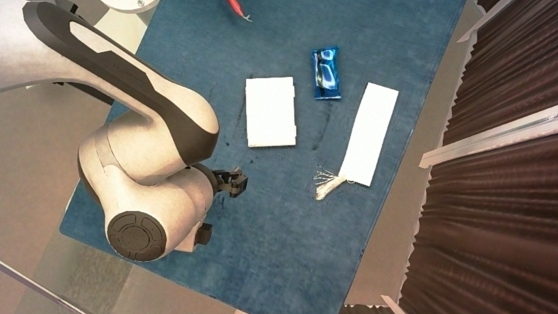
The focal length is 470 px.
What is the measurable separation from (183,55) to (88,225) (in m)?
0.401

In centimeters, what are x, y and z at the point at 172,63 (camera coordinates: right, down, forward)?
(-22.3, -19.5, 98.5)

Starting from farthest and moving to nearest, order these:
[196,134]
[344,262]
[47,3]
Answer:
[344,262], [196,134], [47,3]

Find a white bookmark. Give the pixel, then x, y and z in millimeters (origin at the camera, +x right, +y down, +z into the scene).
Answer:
(381,104), at (210, -108, 952)

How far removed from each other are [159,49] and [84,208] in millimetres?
363

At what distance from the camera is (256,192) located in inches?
37.48

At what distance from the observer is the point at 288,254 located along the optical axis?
0.937m

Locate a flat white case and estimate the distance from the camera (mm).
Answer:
[268, 123], 945 mm

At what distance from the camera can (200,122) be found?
1.808 feet

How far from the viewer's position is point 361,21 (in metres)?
0.976

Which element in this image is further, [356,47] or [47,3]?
[356,47]

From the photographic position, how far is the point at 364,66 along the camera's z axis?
38.04 inches

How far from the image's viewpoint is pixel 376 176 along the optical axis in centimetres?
94.4

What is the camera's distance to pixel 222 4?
3.256ft

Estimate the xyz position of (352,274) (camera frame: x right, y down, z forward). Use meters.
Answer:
(0.148, 0.236, 0.928)

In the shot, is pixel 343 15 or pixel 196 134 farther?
pixel 343 15

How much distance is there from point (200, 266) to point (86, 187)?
407mm

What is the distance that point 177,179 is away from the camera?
64.2cm

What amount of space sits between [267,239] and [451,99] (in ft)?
3.081
